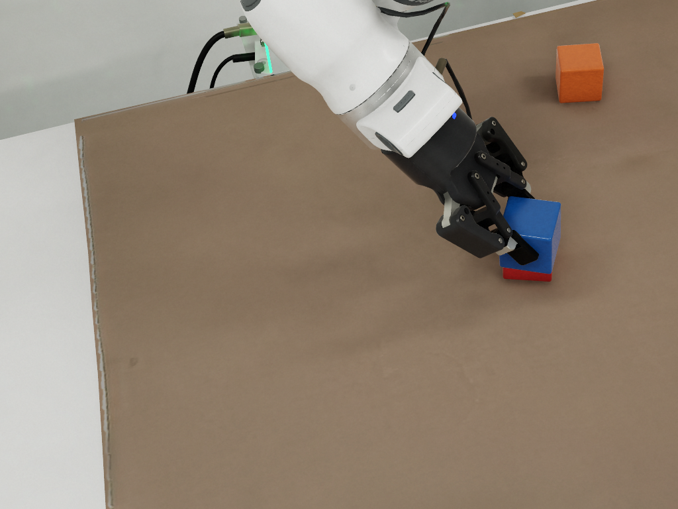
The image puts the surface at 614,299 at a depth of 104.0 cm.
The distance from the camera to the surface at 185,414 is 100.9 cm.
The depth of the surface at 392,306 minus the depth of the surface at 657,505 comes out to 17.8 cm.
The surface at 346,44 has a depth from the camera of 83.7 cm.
